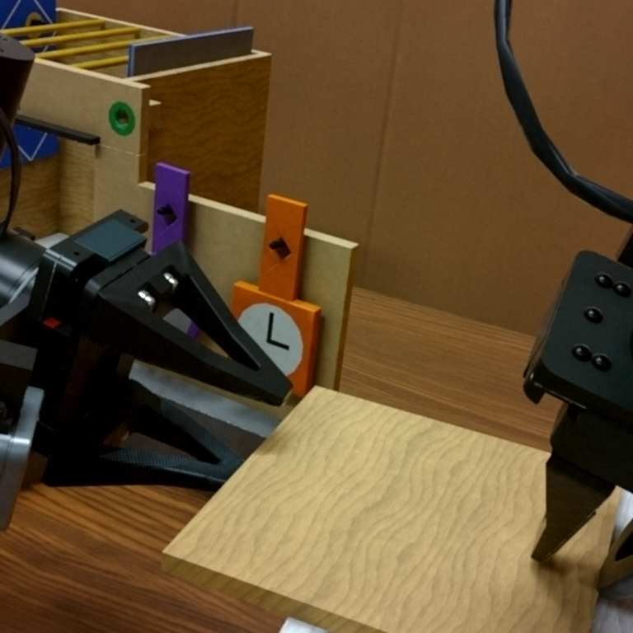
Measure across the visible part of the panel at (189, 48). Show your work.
Actual size ≈ 2.0 cm
Opposite edges: (187, 35), (192, 65)
Size in pixels = √((192 - 187)² + (65 - 35)²) = 30 px
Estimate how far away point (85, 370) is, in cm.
41.5
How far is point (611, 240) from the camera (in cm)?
81.1
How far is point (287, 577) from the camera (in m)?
0.344
